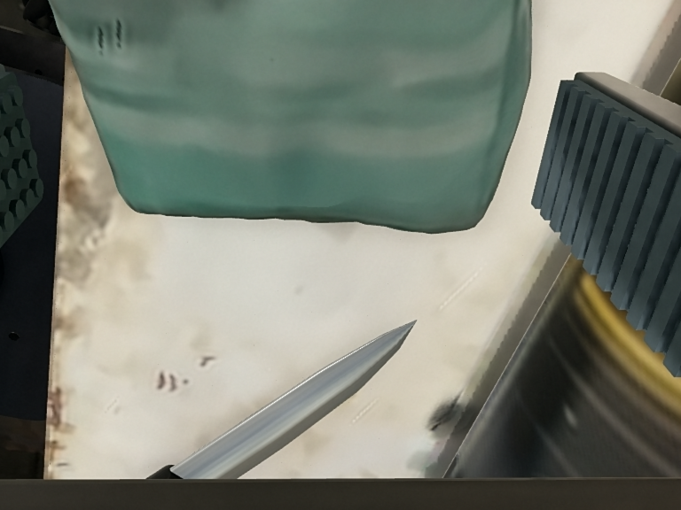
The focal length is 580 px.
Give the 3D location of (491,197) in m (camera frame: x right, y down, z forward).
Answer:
(0.060, -0.023, 0.235)

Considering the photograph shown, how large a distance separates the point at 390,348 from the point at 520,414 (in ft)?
0.210

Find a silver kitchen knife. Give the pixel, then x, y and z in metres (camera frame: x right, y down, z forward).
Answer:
(312, 405), at (-0.014, 0.077, 0.295)

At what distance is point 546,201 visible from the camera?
0.100 m

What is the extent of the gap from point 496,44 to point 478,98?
0.018 m

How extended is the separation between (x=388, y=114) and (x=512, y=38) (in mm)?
47

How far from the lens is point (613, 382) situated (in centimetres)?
21.9

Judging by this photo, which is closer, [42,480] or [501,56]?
[42,480]

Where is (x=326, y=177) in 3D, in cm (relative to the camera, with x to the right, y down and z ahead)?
(-0.5, -2.8, 21.2)

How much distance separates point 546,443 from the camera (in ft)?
0.800

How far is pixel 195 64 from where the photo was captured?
0.190 m

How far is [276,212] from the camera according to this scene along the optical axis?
0.232 meters

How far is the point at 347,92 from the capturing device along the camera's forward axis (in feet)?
0.631

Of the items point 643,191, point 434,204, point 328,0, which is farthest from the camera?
point 434,204

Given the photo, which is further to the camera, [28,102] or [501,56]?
[28,102]

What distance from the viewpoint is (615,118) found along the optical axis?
0.080 m

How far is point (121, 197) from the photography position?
229 millimetres

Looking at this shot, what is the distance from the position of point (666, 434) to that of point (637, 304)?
157 mm
